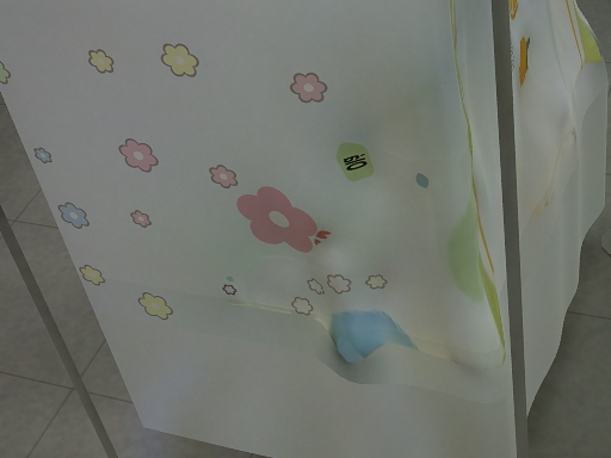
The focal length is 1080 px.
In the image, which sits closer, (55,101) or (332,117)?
(332,117)

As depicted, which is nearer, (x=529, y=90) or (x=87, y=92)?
(x=87, y=92)

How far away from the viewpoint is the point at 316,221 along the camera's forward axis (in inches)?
75.70

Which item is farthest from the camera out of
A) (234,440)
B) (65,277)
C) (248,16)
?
(65,277)

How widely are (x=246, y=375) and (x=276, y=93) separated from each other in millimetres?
799

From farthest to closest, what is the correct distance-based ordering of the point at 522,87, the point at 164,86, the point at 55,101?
the point at 522,87, the point at 55,101, the point at 164,86

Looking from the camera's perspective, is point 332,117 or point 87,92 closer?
point 332,117

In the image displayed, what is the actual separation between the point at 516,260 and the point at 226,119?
1.801 feet

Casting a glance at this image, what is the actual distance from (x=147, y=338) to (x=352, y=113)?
87.9 centimetres

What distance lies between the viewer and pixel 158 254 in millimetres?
2169

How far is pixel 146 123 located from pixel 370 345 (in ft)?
1.962

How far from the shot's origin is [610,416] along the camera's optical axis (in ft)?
8.910

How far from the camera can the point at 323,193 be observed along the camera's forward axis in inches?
73.86

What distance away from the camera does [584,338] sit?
291.6 centimetres

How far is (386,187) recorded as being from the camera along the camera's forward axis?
72.45 inches

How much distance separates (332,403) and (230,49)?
0.864 m

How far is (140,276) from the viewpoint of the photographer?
224.2 centimetres

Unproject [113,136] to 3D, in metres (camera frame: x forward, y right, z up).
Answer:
(1.976, -0.349, 0.169)

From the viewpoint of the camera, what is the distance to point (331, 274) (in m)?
2.003

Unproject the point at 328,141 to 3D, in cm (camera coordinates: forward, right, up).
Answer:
(180.4, 3.9, 14.6)

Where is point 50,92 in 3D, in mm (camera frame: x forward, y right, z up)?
(1956, -460, 247)

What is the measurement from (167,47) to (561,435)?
1.502m

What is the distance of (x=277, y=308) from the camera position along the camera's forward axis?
2.151 m
